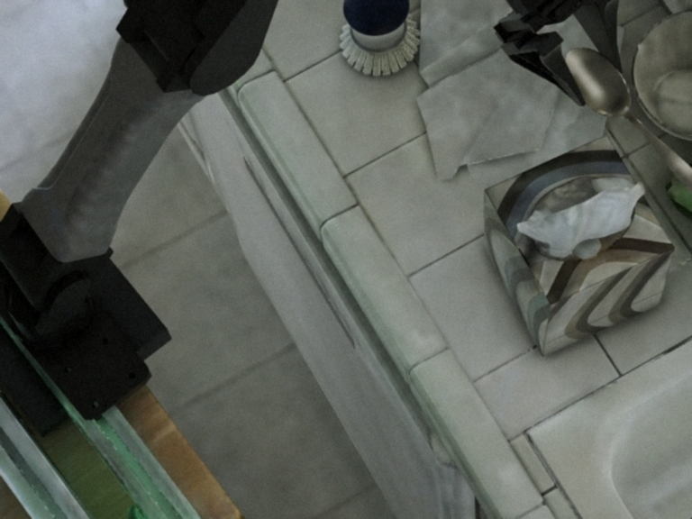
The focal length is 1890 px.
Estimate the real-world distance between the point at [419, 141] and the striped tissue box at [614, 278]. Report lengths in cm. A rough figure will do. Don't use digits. Twenty-seven centimetres
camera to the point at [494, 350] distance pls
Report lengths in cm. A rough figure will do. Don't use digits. One hundred sixty-two centimetres
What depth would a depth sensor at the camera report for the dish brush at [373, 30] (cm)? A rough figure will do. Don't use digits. One hundred sixty-six centimetres
